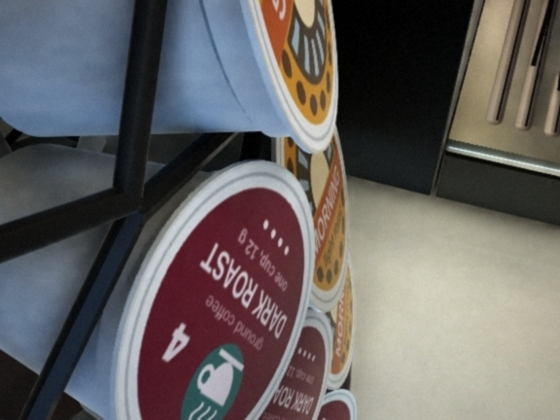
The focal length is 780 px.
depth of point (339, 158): 18.5 centimetres
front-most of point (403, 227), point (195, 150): Point (195, 150)
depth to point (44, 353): 11.5 centimetres
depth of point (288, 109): 10.0 centimetres
